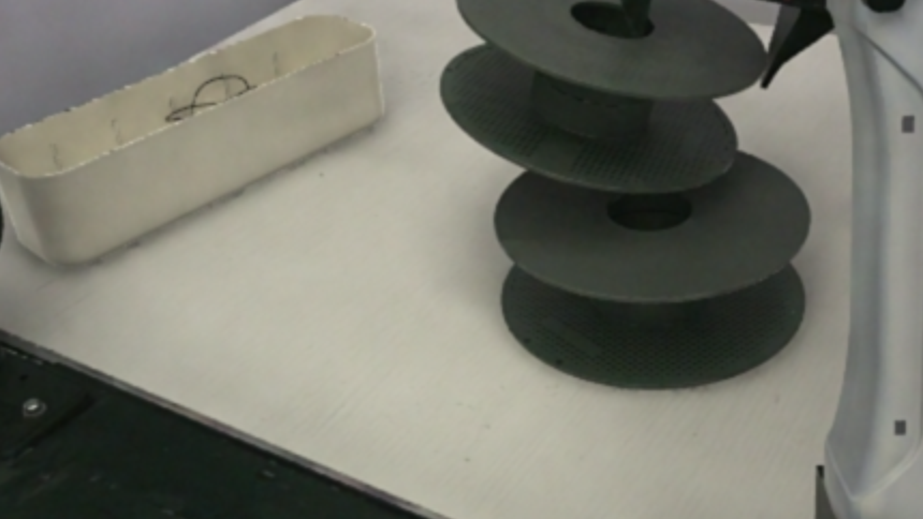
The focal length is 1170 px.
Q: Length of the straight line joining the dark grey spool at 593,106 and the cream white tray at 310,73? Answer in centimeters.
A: 32.6 cm
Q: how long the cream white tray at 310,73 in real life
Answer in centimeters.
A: 32.8 cm
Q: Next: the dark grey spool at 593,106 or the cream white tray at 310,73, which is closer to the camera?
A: The dark grey spool
